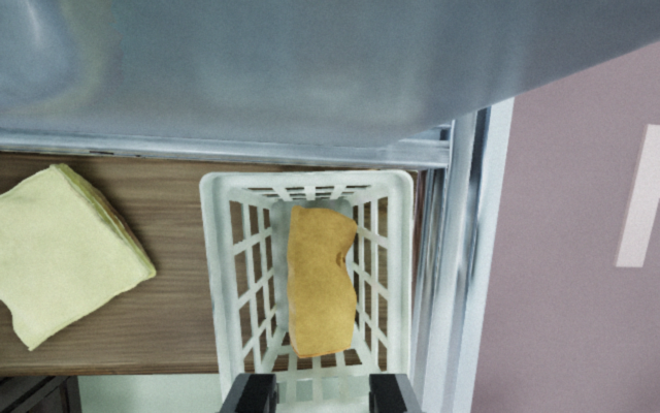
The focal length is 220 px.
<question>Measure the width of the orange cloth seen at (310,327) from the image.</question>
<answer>About 0.042 m, judging by the image.</answer>
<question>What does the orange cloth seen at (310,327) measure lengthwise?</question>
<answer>Around 0.096 m long.</answer>
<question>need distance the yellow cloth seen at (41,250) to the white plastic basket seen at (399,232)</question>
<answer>Approximately 0.238 m.</answer>
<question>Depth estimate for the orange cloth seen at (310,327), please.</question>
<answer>I'd estimate 0.139 m.</answer>
